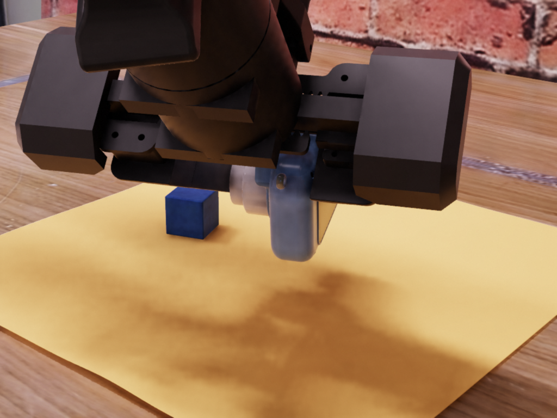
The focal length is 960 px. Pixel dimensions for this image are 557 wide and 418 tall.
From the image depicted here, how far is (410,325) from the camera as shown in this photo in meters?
0.487

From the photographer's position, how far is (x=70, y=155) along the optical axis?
0.401 meters

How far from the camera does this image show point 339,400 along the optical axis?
42.3 centimetres

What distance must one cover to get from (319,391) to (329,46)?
701mm

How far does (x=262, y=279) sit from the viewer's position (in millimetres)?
533

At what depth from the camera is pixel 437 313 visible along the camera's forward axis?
0.499 meters

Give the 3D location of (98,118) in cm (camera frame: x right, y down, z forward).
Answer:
(-7.5, -3.7, 39.7)

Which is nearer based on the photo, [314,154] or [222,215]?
[314,154]

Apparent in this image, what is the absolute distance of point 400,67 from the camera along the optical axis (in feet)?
1.232

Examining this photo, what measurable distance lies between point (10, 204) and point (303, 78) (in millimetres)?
308

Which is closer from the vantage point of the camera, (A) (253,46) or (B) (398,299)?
(A) (253,46)

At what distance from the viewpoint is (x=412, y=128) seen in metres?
0.365

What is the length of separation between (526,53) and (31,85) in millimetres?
665

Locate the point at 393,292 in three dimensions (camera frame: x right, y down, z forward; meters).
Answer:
(0.062, 0.045, 0.520)

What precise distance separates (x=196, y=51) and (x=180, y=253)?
0.303m

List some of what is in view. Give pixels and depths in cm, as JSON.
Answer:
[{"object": "blue block", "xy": [198, 204], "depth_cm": 57.2}]

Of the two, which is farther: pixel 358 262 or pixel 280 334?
pixel 358 262

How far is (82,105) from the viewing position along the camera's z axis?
39.8 cm
